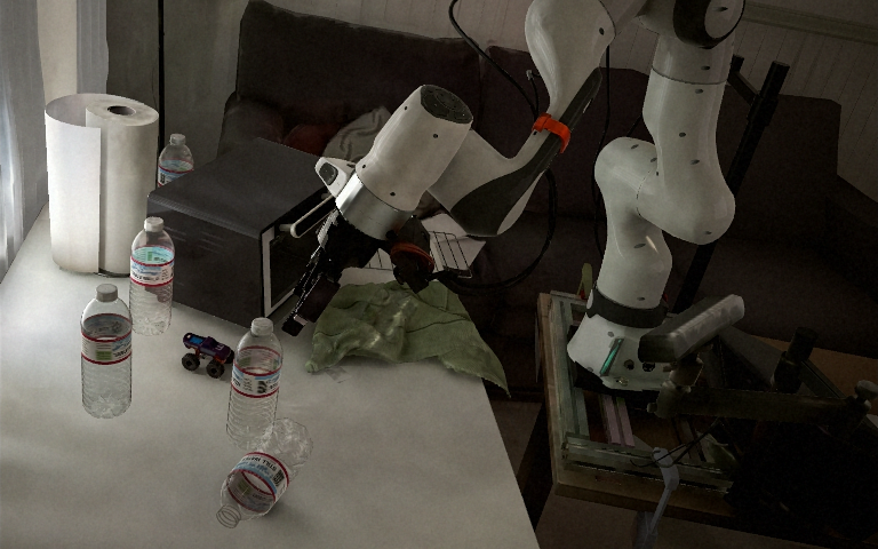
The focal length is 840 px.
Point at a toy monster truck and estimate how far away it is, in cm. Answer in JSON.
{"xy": [204, 344], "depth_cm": 127.6}
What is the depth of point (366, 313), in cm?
148.6
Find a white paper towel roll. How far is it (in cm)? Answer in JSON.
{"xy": [90, 228], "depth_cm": 141.6}
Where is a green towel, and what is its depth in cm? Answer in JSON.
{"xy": [397, 337], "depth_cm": 143.1}
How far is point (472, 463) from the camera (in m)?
1.230
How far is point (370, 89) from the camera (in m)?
2.754
